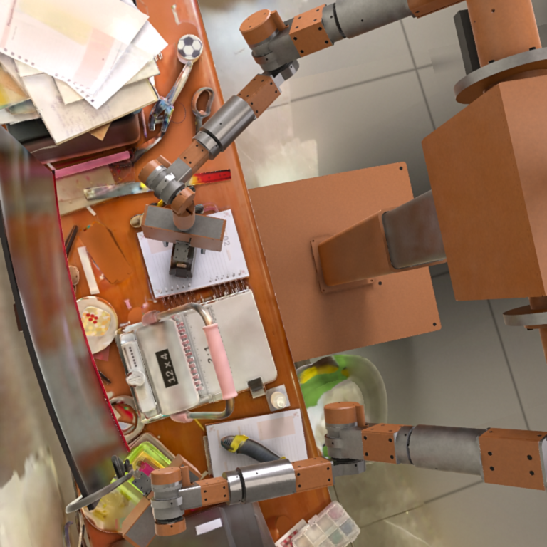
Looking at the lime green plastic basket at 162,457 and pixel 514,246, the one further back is the lime green plastic basket at 162,457.
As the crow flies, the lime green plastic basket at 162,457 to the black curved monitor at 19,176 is 24.7 in.
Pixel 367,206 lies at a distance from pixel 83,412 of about 47.6 in.
